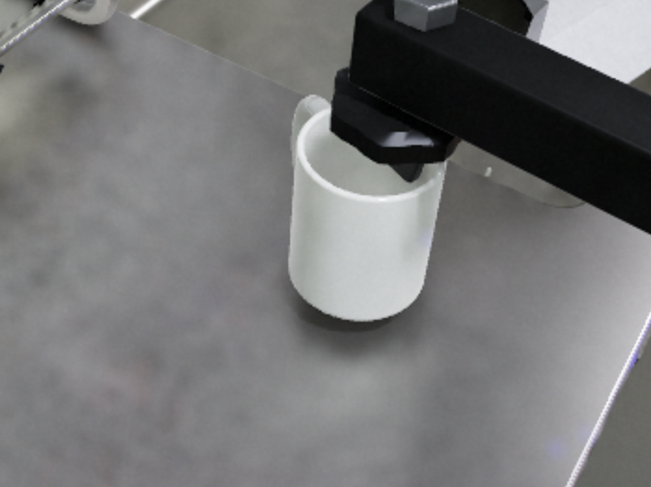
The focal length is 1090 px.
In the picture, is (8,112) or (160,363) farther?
(8,112)

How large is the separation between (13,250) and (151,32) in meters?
0.240

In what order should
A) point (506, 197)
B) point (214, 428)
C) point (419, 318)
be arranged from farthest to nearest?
point (506, 197)
point (419, 318)
point (214, 428)

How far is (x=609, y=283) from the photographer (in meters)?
0.706

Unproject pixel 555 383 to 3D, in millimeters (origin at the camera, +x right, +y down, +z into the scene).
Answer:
(138, 84, 648)

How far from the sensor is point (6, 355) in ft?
2.077

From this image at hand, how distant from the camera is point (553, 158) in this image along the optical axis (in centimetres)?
24.2

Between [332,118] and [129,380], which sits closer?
[332,118]

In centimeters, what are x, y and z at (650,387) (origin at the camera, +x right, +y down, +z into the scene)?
(52.3, 23.3, 173.6)

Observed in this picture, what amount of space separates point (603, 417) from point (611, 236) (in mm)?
150

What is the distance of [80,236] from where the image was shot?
69.9 cm

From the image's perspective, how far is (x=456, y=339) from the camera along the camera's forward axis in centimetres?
66.5

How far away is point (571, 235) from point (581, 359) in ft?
0.348

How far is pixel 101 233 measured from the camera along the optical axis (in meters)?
0.702

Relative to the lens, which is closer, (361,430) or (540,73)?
(540,73)

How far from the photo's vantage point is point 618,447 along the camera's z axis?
1655 millimetres

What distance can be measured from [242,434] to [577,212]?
0.954 feet

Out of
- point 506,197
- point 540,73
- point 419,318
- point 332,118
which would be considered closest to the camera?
point 540,73

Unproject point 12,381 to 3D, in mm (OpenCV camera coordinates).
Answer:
(-176, 78, 621)

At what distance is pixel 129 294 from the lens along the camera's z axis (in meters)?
0.670

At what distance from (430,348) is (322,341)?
66 mm

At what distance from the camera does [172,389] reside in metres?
0.626

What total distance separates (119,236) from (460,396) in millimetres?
239
